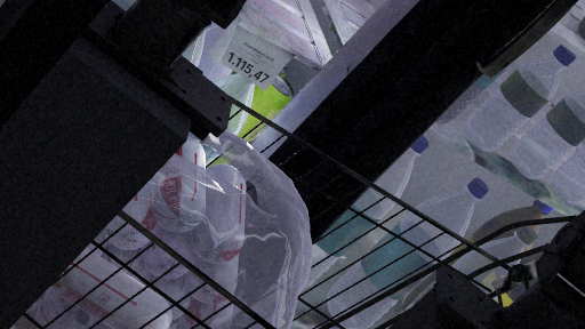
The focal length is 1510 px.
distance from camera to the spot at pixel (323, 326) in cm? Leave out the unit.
212
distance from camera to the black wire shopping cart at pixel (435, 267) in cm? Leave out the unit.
208
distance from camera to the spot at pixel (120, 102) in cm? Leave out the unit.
127
